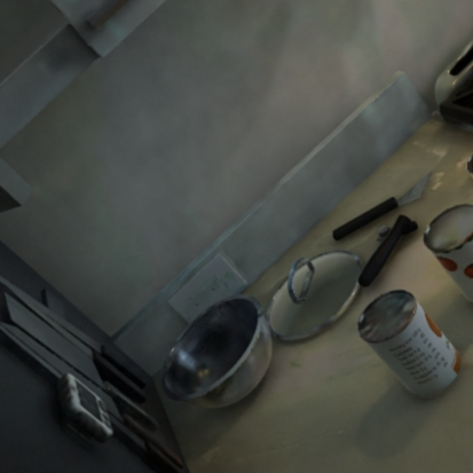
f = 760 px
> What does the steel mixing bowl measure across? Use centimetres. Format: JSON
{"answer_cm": 17.4}
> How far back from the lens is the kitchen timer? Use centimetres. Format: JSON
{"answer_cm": 81.9}
